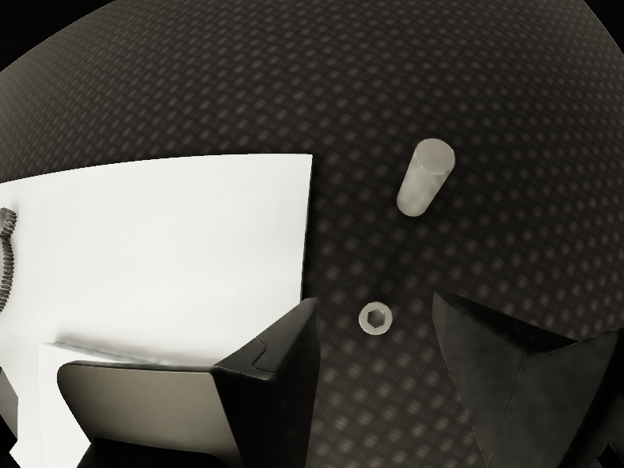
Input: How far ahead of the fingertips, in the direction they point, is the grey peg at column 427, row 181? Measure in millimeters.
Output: around 31 mm
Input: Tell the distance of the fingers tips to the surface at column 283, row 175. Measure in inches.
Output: around 4 in
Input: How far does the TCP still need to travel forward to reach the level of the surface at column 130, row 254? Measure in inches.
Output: around 2 in
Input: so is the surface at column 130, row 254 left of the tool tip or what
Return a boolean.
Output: true
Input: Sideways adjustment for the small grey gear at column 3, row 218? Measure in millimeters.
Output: 250 mm to the left
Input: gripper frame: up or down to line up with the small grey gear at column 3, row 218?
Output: up
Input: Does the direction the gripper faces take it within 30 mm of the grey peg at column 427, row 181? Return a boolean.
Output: false
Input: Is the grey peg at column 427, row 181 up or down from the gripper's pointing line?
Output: up
